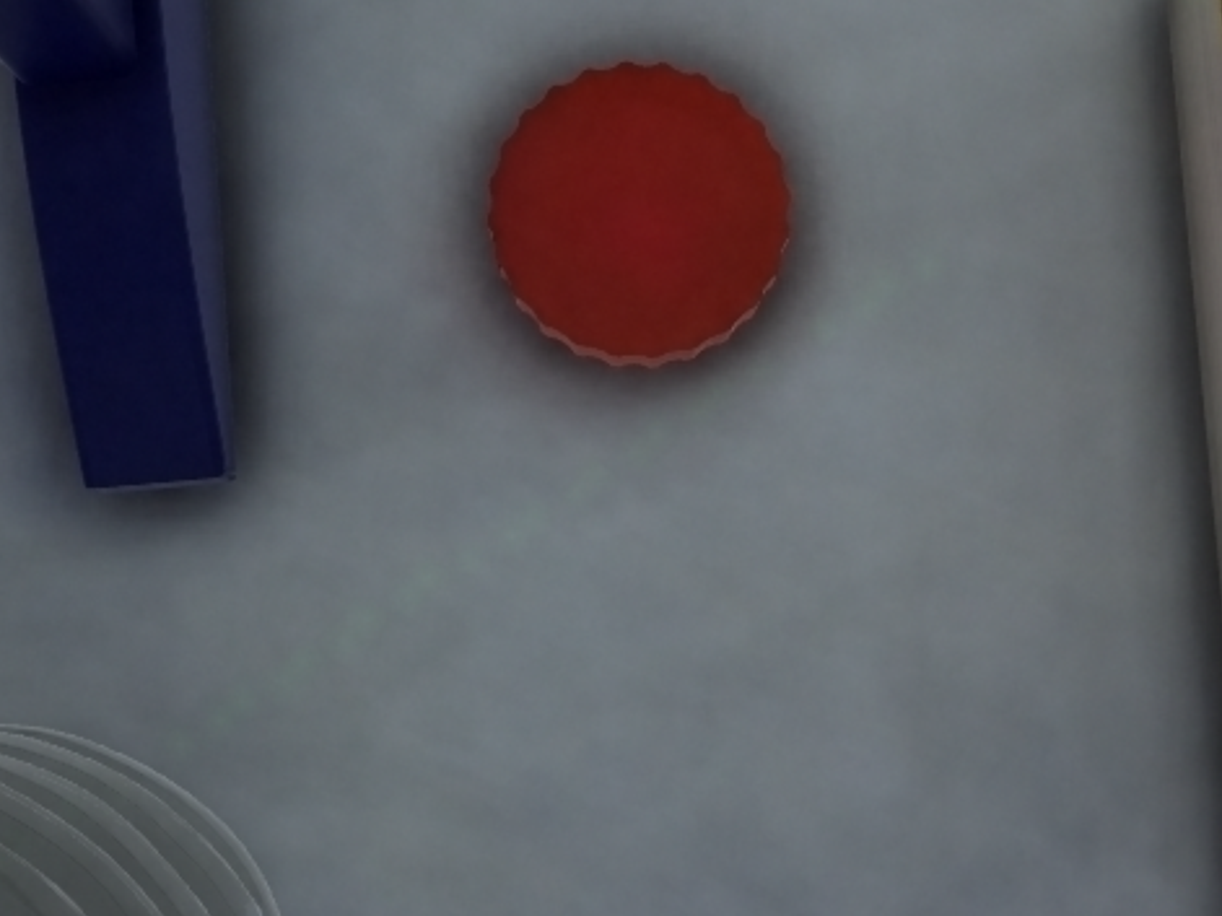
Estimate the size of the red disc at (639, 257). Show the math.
Actual size ≈ 3.2 cm
Edges: (639, 65), (639, 362)
Apparent size = 362 - 65 = 297 px
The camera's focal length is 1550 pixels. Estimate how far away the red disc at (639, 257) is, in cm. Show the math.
Depth = focal length · actual size / apparent size = 1550 · 3.2 / 297 = 16.7 cm
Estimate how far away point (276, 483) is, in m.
0.167
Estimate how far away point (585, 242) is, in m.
0.164
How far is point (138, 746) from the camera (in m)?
0.163
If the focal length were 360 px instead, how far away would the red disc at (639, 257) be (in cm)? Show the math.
Depth = focal length · actual size / apparent size = 360 · 3.2 / 297 = 3.9 cm
